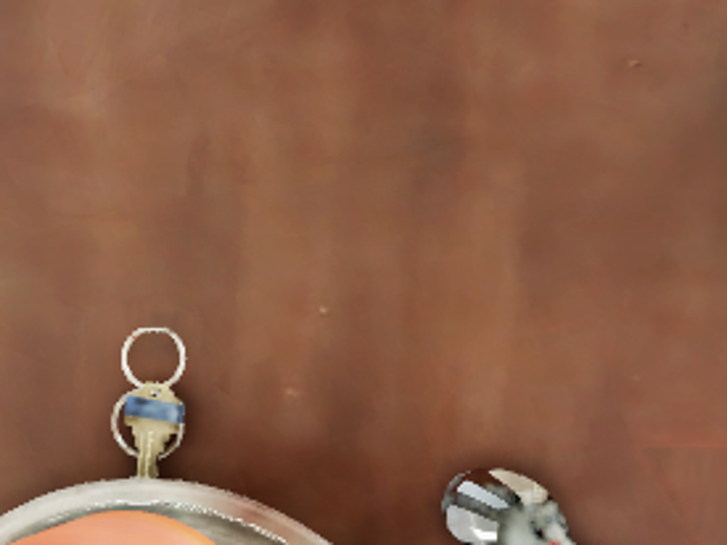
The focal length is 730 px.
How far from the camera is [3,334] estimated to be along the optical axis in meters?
0.251

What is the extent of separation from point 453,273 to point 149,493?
0.121 meters

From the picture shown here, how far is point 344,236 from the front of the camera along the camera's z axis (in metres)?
0.250

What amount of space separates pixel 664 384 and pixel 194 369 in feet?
0.507

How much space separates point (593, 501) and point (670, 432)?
0.032 meters

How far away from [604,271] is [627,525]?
8.2 centimetres

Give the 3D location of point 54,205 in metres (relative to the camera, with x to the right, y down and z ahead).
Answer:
(-0.113, -0.024, 0.253)

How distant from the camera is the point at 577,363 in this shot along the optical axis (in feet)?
0.808

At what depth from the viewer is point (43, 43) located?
0.256 m

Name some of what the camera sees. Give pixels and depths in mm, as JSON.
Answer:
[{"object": "spoon", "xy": [471, 506], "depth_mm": 233}]

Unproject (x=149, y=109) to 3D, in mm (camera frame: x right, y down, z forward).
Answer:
(-77, -57, 254)

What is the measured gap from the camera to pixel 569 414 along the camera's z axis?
246 millimetres

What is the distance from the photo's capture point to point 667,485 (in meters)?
0.244

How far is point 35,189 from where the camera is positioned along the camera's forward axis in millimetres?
254

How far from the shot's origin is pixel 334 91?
25.3cm
